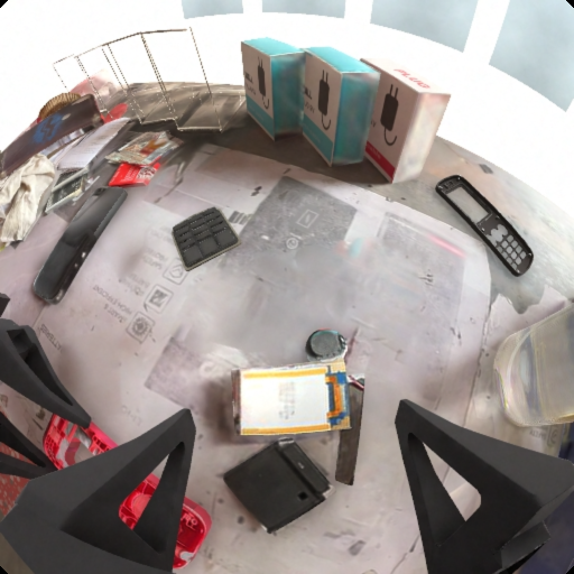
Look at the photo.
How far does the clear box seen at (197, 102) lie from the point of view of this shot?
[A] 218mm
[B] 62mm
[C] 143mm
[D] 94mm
A
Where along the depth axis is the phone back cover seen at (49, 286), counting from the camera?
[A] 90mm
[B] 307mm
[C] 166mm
C
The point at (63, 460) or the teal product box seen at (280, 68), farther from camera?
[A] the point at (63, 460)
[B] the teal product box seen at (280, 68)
B
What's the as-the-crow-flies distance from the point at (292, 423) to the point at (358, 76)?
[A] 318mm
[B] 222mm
B
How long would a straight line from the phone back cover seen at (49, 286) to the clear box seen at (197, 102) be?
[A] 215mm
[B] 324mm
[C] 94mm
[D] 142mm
A
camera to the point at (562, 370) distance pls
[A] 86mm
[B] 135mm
A
